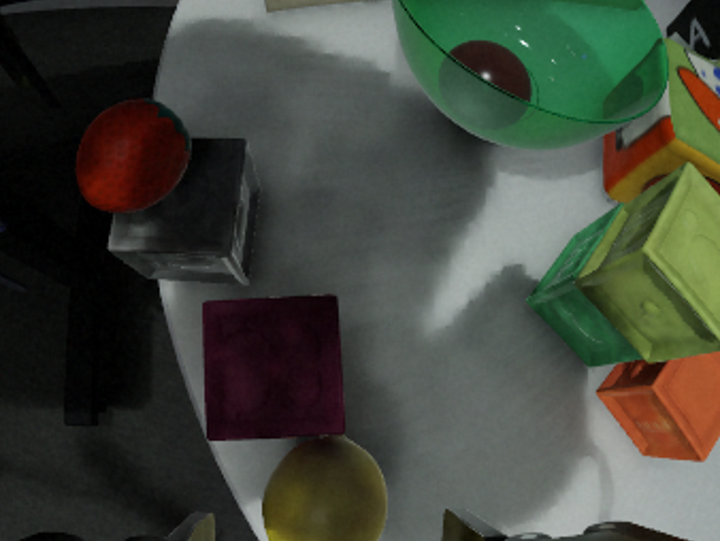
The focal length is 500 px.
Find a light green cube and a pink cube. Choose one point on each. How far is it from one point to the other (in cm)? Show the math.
Light green cube: at (695, 265), depth ≈ 14.1 cm
Pink cube: at (288, 361), depth ≈ 18.9 cm
Gap in the image plane ≈ 15.3 cm
Depth gap = 18.9 − 14.1 = 4.8 cm
Distance = √(gap in the image plane² + depth gap²) = √(15.3² + 4.8²) = 16.0 cm
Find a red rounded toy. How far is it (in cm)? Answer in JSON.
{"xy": [135, 169], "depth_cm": 16.5}
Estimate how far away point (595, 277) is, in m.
0.17
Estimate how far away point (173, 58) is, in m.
0.27
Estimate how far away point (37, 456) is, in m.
0.96
